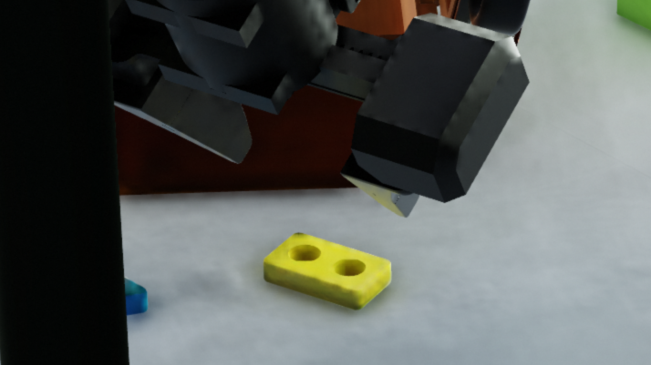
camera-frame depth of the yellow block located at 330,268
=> 4 feet
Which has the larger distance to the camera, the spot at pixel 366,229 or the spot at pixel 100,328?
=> the spot at pixel 366,229
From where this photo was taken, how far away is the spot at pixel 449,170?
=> 4 feet
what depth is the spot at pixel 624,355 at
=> 4 feet
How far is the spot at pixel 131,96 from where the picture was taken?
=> 4 feet
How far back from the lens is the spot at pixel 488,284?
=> 4 feet
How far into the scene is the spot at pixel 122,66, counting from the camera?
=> 4 feet
